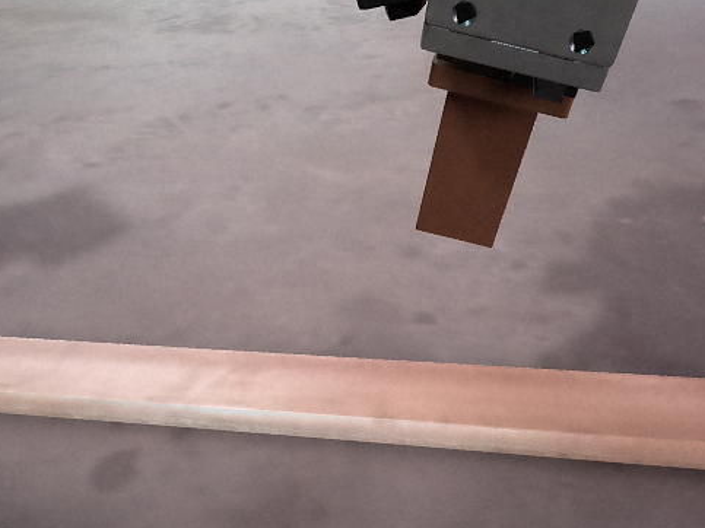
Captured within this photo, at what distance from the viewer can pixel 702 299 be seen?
38.0 centimetres

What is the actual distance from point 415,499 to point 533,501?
0.163ft

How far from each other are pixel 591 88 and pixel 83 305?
0.361 m

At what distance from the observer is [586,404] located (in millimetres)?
304

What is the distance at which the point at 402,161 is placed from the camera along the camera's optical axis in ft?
1.826

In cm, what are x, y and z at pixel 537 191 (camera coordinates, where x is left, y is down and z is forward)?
(-13.3, -5.2, 49.6)

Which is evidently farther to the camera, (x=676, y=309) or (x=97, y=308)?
(x=97, y=308)

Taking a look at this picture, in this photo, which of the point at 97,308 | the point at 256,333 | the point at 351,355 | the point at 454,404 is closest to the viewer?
the point at 454,404

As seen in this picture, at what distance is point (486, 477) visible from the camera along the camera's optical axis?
0.299 metres

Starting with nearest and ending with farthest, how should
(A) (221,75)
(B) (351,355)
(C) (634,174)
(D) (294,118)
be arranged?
(B) (351,355) < (C) (634,174) < (D) (294,118) < (A) (221,75)

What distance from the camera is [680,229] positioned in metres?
0.439

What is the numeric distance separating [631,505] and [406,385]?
0.111 m

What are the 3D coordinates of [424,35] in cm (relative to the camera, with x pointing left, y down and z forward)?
(-1.7, -5.2, 16.1)

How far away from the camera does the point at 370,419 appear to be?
1.030 feet

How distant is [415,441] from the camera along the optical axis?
0.316m

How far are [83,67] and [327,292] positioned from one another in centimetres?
54.9

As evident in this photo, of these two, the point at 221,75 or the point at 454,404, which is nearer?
the point at 454,404

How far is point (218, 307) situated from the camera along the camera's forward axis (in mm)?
423

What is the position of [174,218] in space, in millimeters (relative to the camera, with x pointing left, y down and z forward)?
(127, -33, 517)

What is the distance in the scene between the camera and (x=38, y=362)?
37.3 cm

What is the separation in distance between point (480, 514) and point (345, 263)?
20.1 cm

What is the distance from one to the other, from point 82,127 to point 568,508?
0.569m

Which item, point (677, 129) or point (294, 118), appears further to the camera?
point (294, 118)
